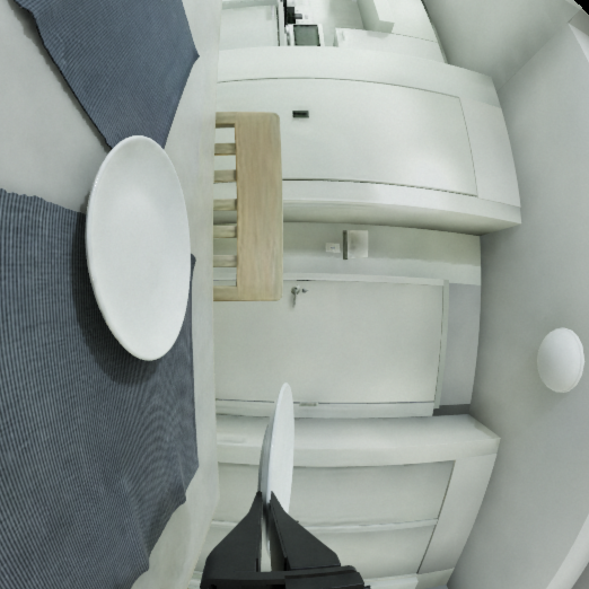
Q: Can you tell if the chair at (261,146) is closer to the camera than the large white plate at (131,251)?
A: no
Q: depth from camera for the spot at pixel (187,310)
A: approx. 416 mm
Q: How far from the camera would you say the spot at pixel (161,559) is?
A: approx. 260 mm
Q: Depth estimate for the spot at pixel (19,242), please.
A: approx. 121 mm
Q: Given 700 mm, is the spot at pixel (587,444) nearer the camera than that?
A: no
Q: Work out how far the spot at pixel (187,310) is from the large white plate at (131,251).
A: approx. 182 mm
